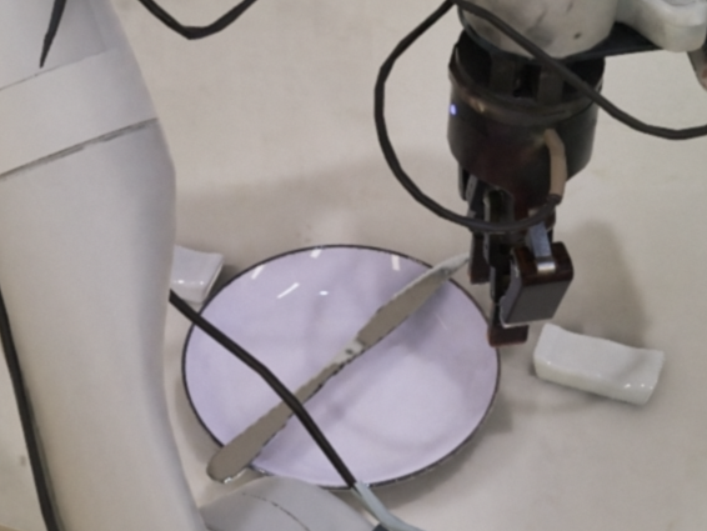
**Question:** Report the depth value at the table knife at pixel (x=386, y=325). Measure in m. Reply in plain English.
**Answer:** About 1.28 m from the camera.

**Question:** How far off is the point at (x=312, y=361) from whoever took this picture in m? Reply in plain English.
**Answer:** 1.29 m from the camera.

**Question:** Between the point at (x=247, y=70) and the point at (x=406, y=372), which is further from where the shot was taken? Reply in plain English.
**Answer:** I'd go with the point at (x=247, y=70).

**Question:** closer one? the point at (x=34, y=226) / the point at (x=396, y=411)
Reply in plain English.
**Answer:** The nearer one is the point at (x=34, y=226).

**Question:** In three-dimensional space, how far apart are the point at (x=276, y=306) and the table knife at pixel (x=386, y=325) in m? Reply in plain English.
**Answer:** roughly 0.08 m

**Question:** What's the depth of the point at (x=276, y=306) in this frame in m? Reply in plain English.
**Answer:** I'd estimate 1.31 m.

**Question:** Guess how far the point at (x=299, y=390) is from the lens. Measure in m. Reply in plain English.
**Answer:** About 1.24 m.

